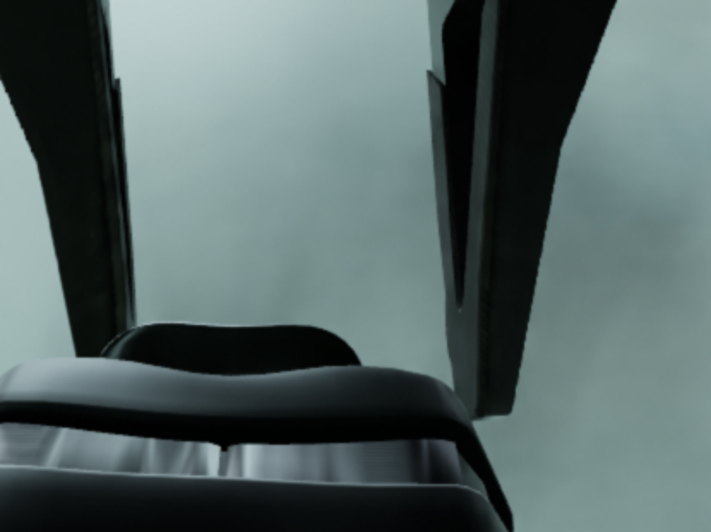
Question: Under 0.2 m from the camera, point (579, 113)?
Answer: no

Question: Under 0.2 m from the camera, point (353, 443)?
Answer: yes

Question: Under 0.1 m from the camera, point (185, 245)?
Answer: no

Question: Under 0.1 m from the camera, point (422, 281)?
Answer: no

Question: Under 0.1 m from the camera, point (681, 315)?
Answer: no

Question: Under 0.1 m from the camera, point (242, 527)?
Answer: yes

